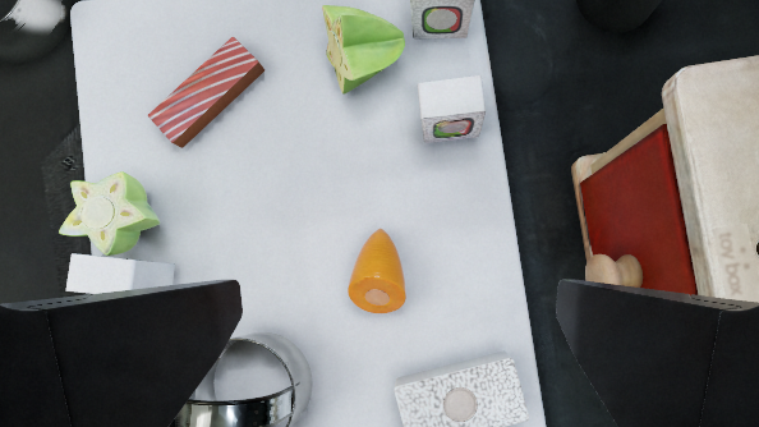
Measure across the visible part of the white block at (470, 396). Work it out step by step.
Actual span ≈ 7.1 cm
Endpoints: (400, 415), (520, 384)
Apparent span = √((520 − 400)² + (415 − 384)²) = 124 px
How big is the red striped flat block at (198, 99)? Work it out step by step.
Actual span ≈ 7.4 cm
Endpoints: (163, 133), (249, 52)
Apparent span = √((249 − 163)² + (133 − 52)²) = 118 px
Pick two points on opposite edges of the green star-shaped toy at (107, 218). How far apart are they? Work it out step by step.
Actual span ≈ 4.5 cm
Endpoints: (95, 245), (129, 174)
Apparent span = √((129 − 95)² + (245 − 174)²) = 79 px
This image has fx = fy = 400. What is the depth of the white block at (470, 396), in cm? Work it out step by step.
Depth = focal length × actual span / apparent span = 400 × 7.1 / 124 = 22.9 cm
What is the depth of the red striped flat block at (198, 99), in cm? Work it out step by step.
Depth = focal length × actual span / apparent span = 400 × 7.4 / 118 = 25.1 cm
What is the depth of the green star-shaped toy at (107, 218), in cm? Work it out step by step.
Depth = focal length × actual span / apparent span = 400 × 4.5 / 79 = 22.8 cm
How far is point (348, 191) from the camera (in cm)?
25.7
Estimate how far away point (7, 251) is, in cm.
26.6
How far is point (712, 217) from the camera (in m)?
0.147
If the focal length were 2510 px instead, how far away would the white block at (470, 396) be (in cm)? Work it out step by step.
Depth = focal length × actual span / apparent span = 2510 × 7.1 / 124 = 143.7 cm
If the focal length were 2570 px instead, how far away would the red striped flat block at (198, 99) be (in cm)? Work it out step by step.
Depth = focal length × actual span / apparent span = 2570 × 7.4 / 118 = 161.2 cm
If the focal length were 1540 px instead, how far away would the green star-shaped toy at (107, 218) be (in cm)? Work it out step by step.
Depth = focal length × actual span / apparent span = 1540 × 4.5 / 79 = 87.7 cm
